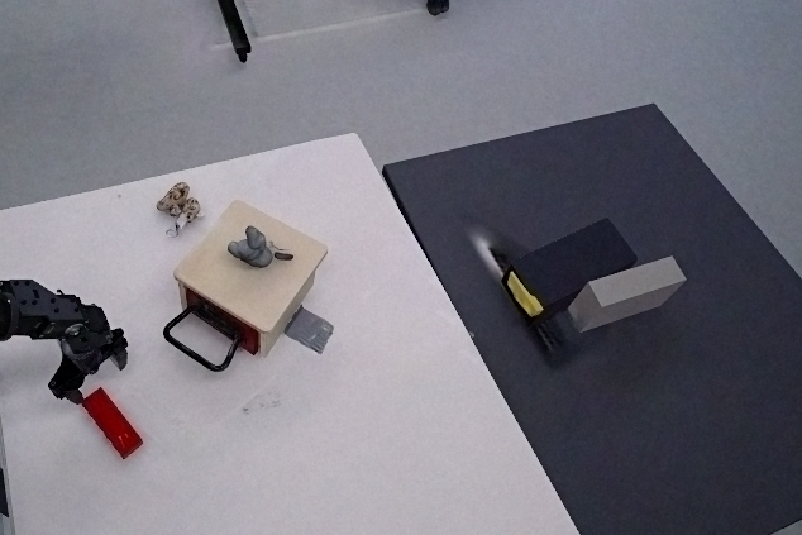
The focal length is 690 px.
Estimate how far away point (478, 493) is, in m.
0.862
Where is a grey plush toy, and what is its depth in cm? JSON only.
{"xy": [259, 253], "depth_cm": 89.0}
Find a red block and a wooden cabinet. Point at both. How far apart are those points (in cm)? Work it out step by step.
Red block: pixel (106, 409), depth ≈ 86.4 cm
Wooden cabinet: pixel (280, 296), depth ≈ 88.6 cm
Difference in the image plane ≈ 25.6 cm
Depth difference = 88.6 - 86.4 = 2.2 cm
Distance = sqrt(difference in the image plane^2 + depth difference^2) = sqrt(25.6^2 + 2.2^2) = 25.7 cm
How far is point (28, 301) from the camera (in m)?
0.680
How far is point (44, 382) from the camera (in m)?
0.892
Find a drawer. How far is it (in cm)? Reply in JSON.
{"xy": [220, 323], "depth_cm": 91.2}
